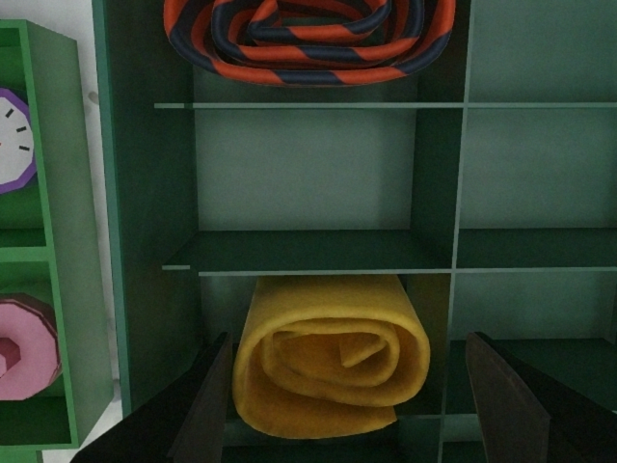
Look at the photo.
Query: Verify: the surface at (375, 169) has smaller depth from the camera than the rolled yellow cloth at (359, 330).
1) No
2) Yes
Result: 1
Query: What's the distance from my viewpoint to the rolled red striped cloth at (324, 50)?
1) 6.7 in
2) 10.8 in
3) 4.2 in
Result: 1
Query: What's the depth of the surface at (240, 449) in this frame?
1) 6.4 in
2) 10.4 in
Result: 2
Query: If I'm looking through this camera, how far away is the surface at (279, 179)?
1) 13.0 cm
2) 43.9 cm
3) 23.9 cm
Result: 3
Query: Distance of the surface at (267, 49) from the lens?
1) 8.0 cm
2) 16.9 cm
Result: 2
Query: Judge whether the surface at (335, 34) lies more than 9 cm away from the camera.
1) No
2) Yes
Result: 2
